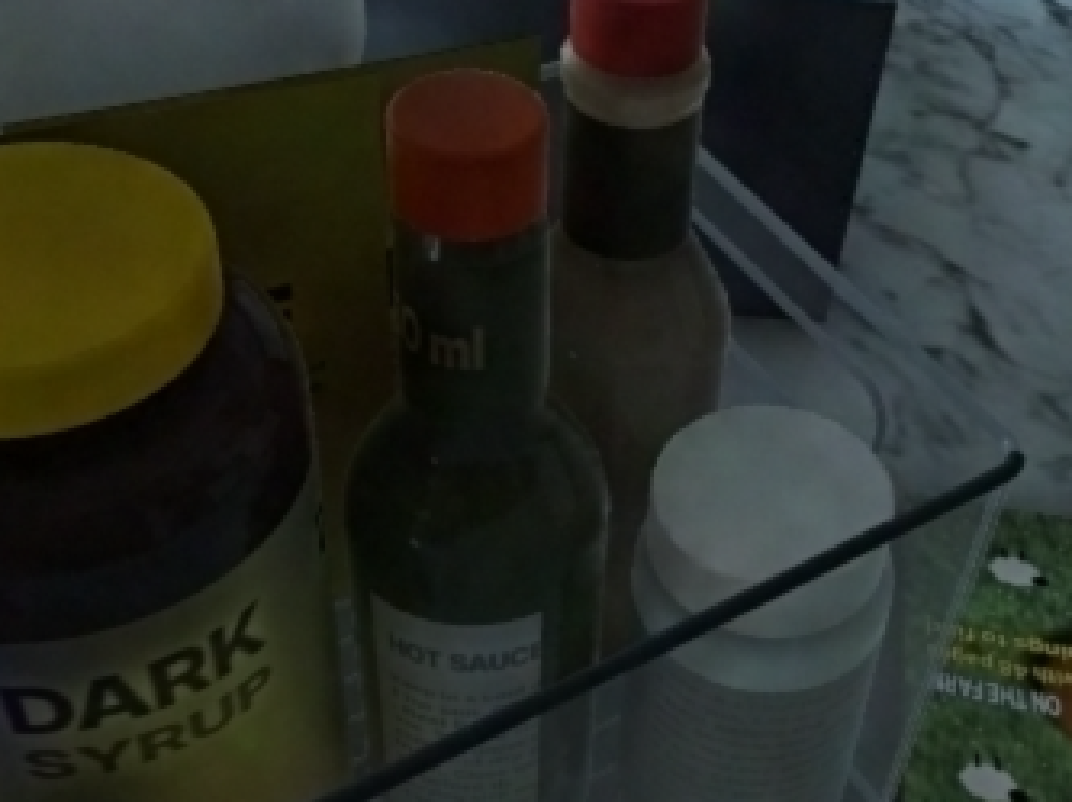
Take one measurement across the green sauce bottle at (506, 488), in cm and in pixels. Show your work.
Actual size ≈ 4.7 cm
Endpoints: (341, 492), (608, 486)
Size in pixels = √((608 - 341)² + (492 - 486)²) = 267 px
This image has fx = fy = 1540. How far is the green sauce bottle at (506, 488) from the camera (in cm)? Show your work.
Distance from the camera = focal length × actual size / size in pixels = 1540 × 4.7 / 267 = 27.1 cm
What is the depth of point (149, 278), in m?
0.225
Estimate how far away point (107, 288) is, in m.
0.223
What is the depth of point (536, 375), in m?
0.257
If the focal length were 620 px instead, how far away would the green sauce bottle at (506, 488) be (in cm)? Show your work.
Distance from the camera = focal length × actual size / size in pixels = 620 × 4.7 / 267 = 10.9 cm
